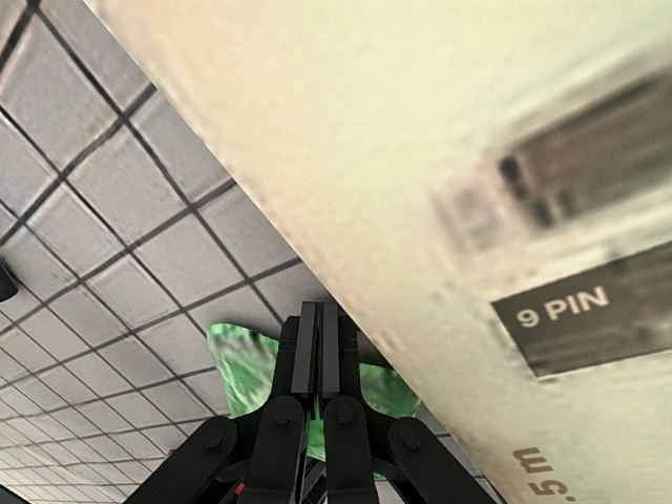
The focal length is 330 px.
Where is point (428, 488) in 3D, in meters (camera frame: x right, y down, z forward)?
(0.023, 0.058, 0.081)

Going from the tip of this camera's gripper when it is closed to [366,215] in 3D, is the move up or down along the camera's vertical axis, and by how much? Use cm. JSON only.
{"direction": "up", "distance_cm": 3.8}

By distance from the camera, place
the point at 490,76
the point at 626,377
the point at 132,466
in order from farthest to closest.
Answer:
the point at 132,466 > the point at 626,377 > the point at 490,76

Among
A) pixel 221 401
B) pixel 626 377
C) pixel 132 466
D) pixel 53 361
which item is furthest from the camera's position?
pixel 132 466

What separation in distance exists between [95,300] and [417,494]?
0.596 ft

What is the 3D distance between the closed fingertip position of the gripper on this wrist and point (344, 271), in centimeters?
5.5

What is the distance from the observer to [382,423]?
0.096 metres

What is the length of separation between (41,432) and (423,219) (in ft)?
1.411

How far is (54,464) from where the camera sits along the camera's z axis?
357 mm

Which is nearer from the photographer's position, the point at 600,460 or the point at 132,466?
the point at 600,460

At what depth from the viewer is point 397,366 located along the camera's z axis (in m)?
0.093

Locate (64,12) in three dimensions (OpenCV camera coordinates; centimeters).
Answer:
(-8.5, -7.5, 10.2)

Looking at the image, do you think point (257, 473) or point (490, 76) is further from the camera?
point (257, 473)

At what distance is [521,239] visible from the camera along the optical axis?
0.214ft

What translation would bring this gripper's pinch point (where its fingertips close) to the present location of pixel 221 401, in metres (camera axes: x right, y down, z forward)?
(-0.064, 0.061, 0.071)

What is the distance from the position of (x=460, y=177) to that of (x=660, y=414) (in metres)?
0.077

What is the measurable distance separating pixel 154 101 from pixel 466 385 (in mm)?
132

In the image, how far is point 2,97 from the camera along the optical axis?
4.91 inches

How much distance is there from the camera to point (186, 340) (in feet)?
0.577

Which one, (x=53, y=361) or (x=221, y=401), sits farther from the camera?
(x=53, y=361)

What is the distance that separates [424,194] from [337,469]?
72 mm

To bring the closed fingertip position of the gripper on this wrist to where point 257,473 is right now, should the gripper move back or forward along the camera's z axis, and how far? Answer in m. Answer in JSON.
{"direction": "back", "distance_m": 0.045}

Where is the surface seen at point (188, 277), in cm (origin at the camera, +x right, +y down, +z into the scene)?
(-6.8, 1.2, 15.0)

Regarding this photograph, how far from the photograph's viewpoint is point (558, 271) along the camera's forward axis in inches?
2.62

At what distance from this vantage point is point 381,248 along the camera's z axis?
0.244 ft

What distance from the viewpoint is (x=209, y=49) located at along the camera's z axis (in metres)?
0.062
